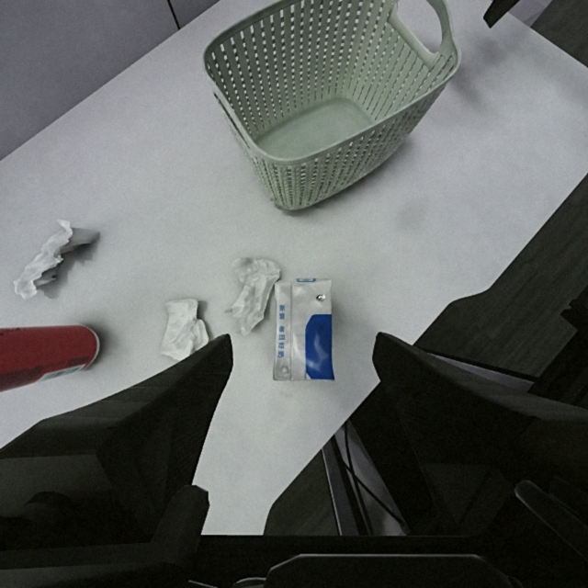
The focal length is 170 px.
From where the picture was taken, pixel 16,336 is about six inches away.
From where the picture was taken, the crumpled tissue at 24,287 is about eight inches away.
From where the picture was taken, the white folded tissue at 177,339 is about eight inches away.
